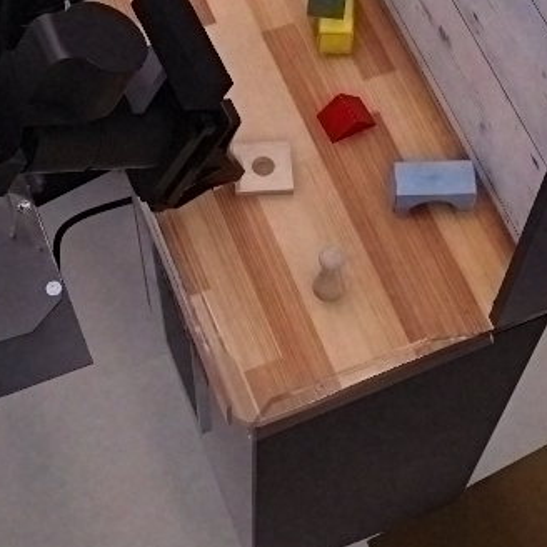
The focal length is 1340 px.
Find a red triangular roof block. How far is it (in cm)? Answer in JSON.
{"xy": [342, 107], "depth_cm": 105.0}
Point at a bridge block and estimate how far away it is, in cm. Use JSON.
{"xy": [424, 184], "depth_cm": 100.3}
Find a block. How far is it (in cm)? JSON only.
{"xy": [277, 180], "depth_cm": 102.9}
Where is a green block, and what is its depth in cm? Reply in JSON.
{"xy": [321, 4], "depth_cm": 106.1}
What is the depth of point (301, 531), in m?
1.29
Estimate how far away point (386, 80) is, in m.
1.08
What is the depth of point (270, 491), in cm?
112.7
